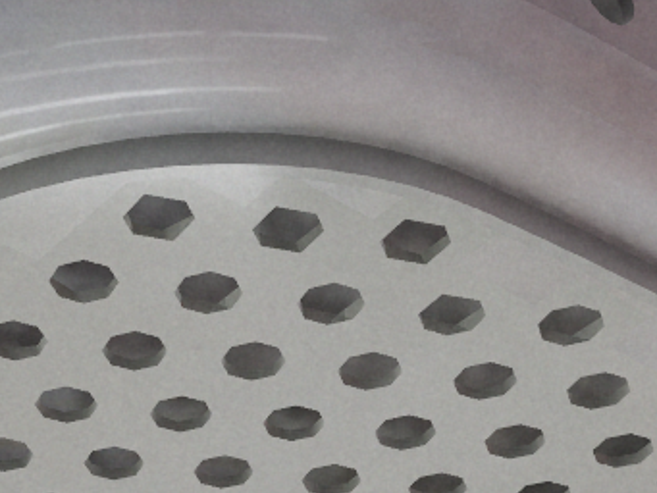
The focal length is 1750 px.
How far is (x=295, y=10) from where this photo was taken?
0.491 ft

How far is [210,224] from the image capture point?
0.164 m

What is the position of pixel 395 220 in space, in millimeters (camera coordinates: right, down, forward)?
(6, -2, 165)

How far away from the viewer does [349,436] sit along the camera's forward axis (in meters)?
0.192

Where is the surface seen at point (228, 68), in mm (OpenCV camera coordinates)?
(-9, -15, 150)

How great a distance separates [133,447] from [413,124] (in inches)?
2.24

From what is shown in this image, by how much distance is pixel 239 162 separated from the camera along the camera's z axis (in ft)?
0.499

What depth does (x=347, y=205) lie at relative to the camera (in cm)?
16.3

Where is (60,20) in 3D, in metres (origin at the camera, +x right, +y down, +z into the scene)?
(-0.023, -0.020, 0.149)

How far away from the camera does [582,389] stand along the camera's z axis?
33.8 centimetres

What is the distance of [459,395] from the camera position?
187 mm

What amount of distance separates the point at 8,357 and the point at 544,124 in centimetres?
6.0

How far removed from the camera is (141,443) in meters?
0.191

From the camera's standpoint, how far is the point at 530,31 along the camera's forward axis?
15.7cm

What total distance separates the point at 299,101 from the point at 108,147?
0.057ft
